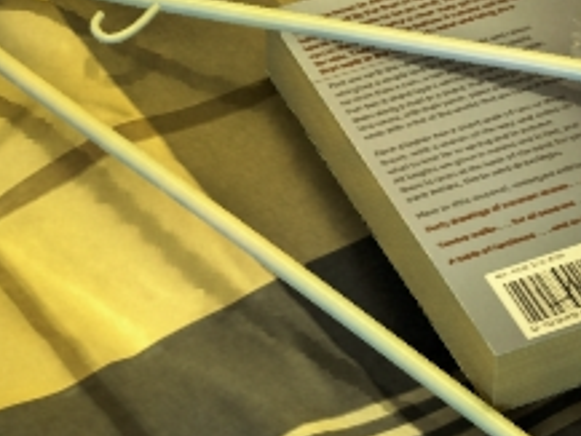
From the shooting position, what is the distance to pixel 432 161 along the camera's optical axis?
95.8 centimetres

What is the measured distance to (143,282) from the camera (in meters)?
0.967

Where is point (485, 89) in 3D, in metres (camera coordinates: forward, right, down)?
(0.982, 0.063, -0.042)

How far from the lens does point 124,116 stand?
1.001 m

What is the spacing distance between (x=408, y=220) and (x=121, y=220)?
0.099 m

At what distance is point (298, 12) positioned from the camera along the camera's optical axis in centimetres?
101.0

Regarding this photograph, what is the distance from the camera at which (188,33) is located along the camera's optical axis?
3.392ft

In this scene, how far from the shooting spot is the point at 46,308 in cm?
95.9

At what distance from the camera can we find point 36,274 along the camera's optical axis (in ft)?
3.175

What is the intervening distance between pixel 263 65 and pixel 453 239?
0.127m

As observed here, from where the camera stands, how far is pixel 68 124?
0.998 m

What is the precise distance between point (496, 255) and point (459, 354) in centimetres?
3.2

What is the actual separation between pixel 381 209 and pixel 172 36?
0.117 meters

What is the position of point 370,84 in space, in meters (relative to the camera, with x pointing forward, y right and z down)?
(0.984, 0.026, -0.043)

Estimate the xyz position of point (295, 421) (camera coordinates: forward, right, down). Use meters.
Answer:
(0.920, 0.002, 0.061)

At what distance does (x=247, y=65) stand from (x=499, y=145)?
108 mm

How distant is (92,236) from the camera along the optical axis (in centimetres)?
97.7
